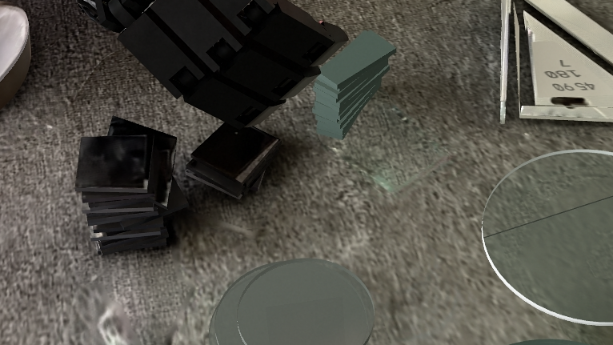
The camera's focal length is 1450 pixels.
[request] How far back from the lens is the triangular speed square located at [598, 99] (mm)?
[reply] 1193
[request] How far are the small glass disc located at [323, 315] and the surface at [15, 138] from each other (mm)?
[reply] 316
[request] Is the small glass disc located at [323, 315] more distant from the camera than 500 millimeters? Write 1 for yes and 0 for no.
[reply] 1
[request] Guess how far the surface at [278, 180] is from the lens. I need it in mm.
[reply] 1154
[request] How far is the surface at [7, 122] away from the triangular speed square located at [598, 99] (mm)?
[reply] 488
